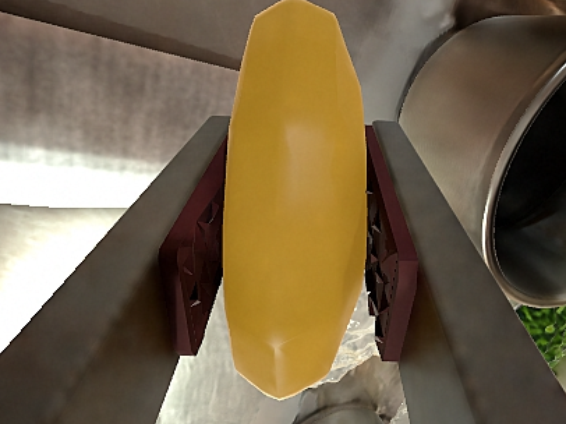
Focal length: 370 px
lens-to-point at [459, 95] distance (m) ... 0.175
greater camera distance (the point at [240, 175], the point at [27, 91]) ... point at [27, 91]
which farther the point at [85, 368] or the point at [142, 169] ... point at [142, 169]
d(the point at [240, 175], the point at [27, 91]) (m) ... 0.166
the point at [78, 87] depth estimate (m) ... 0.171
